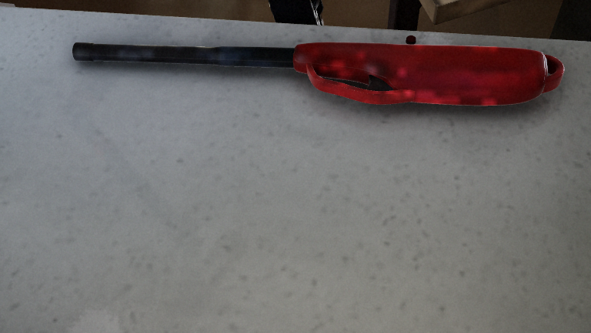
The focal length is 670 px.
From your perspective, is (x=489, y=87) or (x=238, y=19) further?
(x=238, y=19)

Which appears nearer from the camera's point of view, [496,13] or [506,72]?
[506,72]

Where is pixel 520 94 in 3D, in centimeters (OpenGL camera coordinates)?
(12.3, 3.9, -36.5)

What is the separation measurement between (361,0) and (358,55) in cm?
149.1

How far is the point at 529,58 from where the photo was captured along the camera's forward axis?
1.213 ft

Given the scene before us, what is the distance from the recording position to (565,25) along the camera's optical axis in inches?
35.88

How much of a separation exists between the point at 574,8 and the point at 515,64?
1.933 ft

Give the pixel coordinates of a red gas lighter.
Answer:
(378, 64)

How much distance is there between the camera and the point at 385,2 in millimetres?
1805

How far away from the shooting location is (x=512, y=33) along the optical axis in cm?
171.3

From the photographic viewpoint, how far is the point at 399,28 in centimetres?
82.8

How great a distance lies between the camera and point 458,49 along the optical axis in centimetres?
37.8

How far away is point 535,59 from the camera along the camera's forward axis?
1.212 feet

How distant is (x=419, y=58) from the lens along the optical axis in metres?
0.376

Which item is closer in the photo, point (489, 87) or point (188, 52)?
point (489, 87)

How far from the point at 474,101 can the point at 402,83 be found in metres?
0.041

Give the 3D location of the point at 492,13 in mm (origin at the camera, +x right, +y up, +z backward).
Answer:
(518, 401, -1760)

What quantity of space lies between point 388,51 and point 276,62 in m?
0.066
